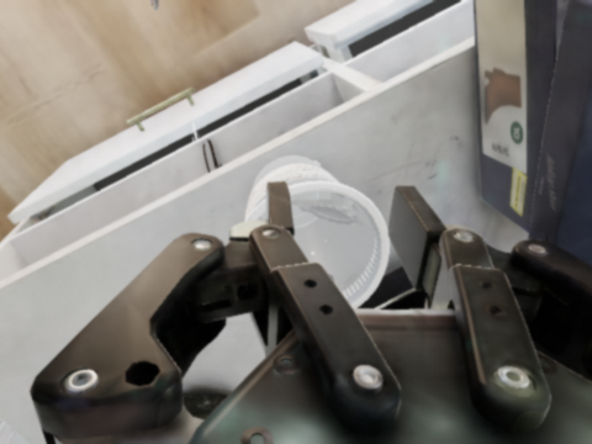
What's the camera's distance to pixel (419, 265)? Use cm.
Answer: 14.3 cm
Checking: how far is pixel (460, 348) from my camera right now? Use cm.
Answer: 9.3 cm
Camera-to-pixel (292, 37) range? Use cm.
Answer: 98.0 cm
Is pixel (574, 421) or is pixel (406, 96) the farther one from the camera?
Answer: Pixel (406, 96)
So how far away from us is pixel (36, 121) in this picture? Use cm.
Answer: 97.6 cm
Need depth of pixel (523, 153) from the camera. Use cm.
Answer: 38.8 cm
